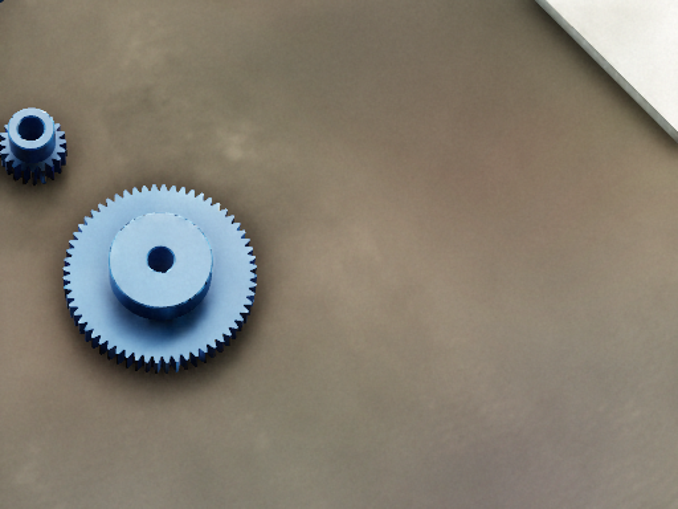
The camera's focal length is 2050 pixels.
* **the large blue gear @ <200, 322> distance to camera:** 65.9 cm
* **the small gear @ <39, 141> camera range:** 66.7 cm
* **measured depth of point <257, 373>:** 66.5 cm
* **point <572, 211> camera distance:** 69.8 cm
